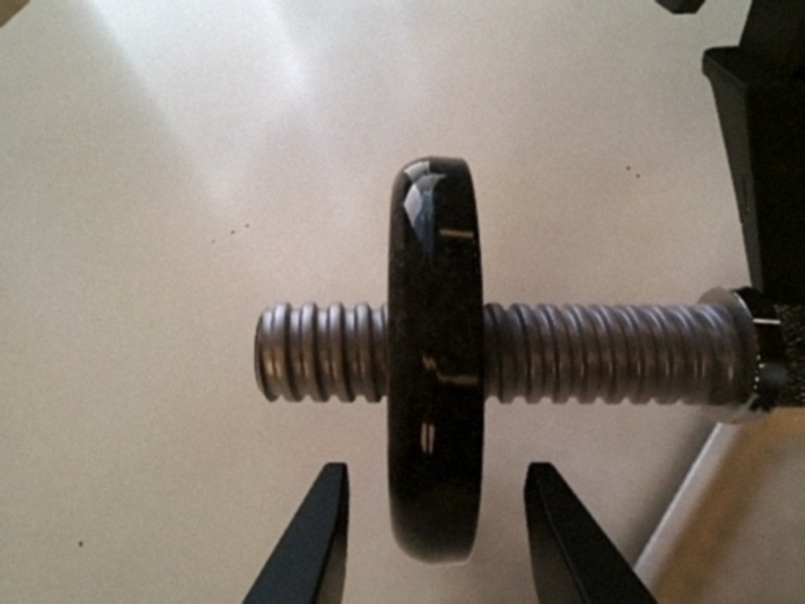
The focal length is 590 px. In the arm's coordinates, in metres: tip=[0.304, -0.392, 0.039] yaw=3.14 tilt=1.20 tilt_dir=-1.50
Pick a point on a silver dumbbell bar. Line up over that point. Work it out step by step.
Silver dumbbell bar: at (713, 348)
Where the gripper would land: (458, 522)
Error right in the picture ~ 0.061 m
Error up in the picture ~ 0.029 m
Picture right, in the arm's axes = (cos(yaw), sin(yaw)) = (cos(3.14), sin(3.14)) = (-1.000, 0.002)
Picture up, in the arm's axes = (-sin(yaw), cos(yaw)) = (-0.002, -1.000)
Move = error right * picture right + error up * picture up = 0.061 * (-1.000, 0.002) + 0.029 * (-0.002, -1.000) = (-0.061, -0.029) m
New position = tip + move = (0.304, -0.392) + (-0.061, -0.029) = (0.243, -0.421) m
Distance to move = sqrt((-0.061)**2 + (-0.029)**2) = 0.068 m
Lined up before the move (within 0.02 m)? 0.068 >= 0.02, so no
